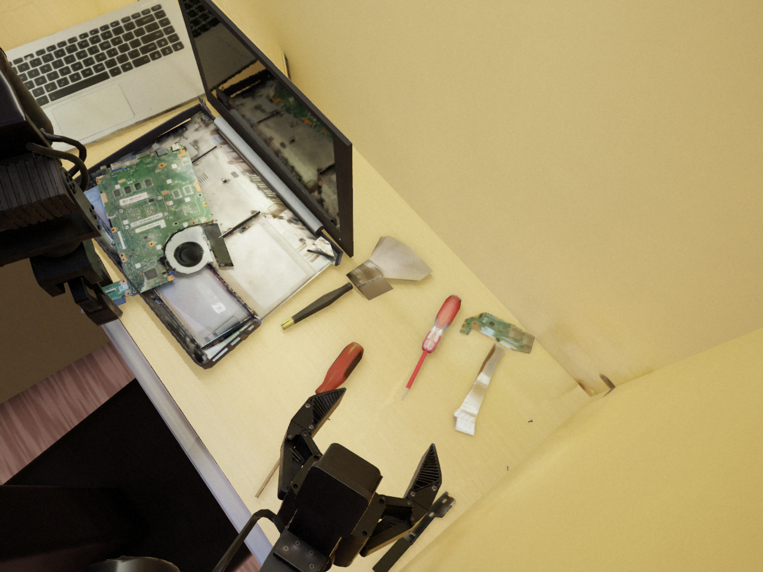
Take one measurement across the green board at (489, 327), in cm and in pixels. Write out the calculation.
Real span ≈ 9.7 cm
Edge pixels: (465, 319), (533, 342)
Apparent span = √((533 - 465)² + (342 - 319)²) = 72 px
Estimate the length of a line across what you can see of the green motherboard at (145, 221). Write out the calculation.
Real span ≈ 13.6 cm
Edge pixels: (112, 232), (207, 203)
Apparent span = √((207 - 112)² + (232 - 203)²) = 99 px
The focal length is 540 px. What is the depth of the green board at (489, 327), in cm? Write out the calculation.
Distance = focal length × real span / apparent span = 540 × 9.7 / 72 = 72.8 cm
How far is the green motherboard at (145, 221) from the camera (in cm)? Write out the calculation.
Distance = focal length × real span / apparent span = 540 × 13.6 / 99 = 74.2 cm
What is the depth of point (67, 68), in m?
0.87
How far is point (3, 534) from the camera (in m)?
0.84
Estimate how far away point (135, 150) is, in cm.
83.2
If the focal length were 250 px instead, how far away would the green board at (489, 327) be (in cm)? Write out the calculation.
Distance = focal length × real span / apparent span = 250 × 9.7 / 72 = 33.7 cm
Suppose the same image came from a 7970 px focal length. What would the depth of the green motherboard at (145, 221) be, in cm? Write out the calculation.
Distance = focal length × real span / apparent span = 7970 × 13.6 / 99 = 1094.9 cm
